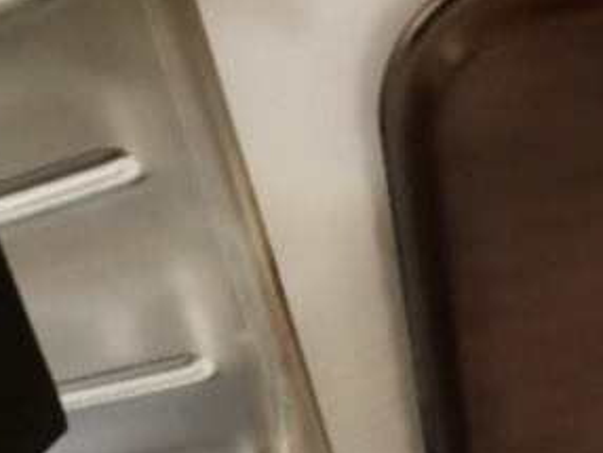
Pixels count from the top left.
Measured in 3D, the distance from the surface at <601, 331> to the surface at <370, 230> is 4.3 in.
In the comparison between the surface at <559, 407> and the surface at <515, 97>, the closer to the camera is the surface at <515, 97>.
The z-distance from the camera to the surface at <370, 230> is 8.5 in.
